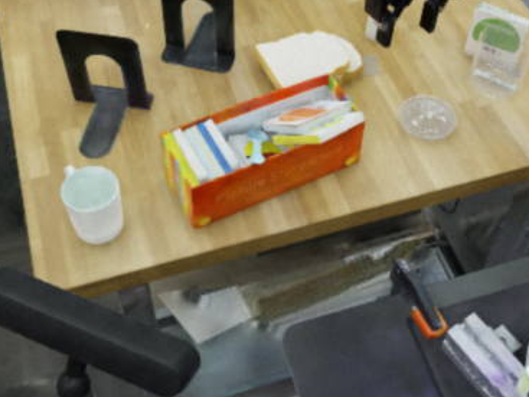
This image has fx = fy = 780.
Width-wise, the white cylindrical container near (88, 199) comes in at 7 cm.
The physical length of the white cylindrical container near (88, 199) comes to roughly 10 cm.
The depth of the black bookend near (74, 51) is 113 cm.
